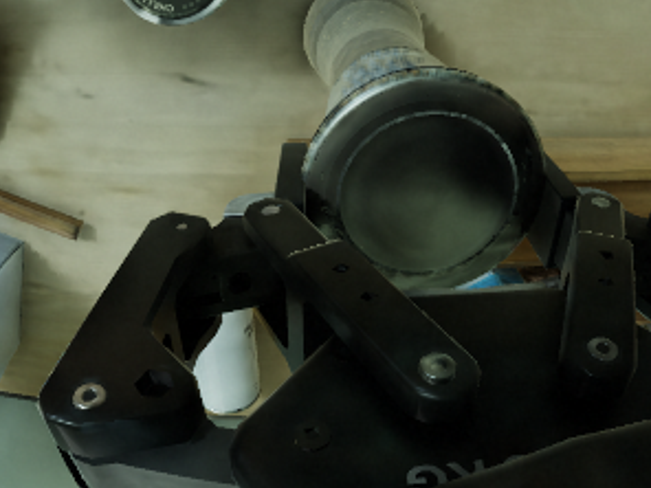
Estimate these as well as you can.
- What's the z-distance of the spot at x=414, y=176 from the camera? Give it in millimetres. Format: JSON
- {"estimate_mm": 136}
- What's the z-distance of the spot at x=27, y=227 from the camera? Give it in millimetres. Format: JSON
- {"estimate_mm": 367}
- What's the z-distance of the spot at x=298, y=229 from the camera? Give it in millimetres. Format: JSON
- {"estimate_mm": 112}
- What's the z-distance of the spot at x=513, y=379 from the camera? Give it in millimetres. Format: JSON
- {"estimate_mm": 82}
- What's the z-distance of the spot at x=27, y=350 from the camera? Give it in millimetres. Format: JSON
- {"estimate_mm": 434}
